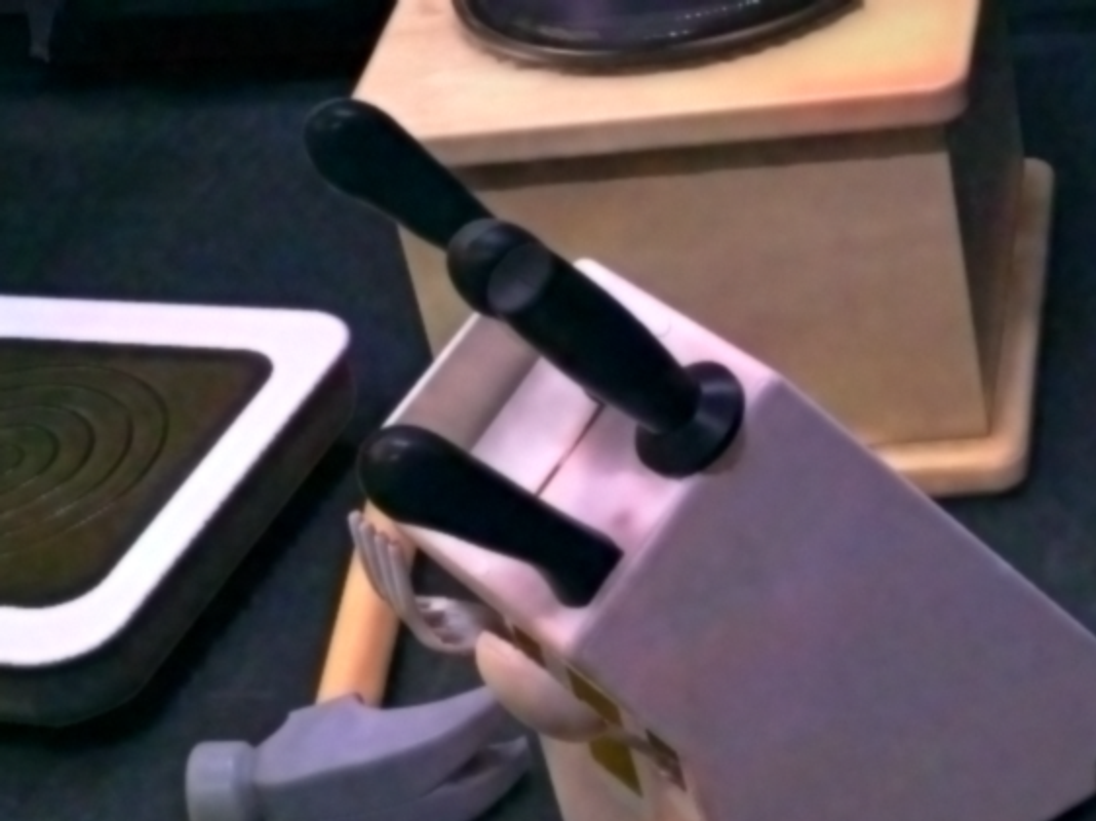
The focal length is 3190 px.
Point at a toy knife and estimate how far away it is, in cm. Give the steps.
Pixel: (371, 170)
Edges: (366, 204), (420, 146)
Span in the image = √((420 − 366)² + (204 − 146)²) = 79 px
Actual span ≈ 1.5 cm
Depth = focal length × actual span ÷ span in the image = 3190 × 1.5 ÷ 79 = 60.6 cm
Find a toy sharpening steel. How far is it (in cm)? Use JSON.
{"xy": [576, 328], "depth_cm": 54.8}
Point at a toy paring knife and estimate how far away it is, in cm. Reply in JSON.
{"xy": [451, 482], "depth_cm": 54.9}
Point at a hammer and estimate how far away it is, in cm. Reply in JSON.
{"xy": [408, 800], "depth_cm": 69.7}
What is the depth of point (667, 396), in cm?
56.8
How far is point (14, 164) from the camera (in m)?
1.018
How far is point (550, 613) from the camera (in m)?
0.584
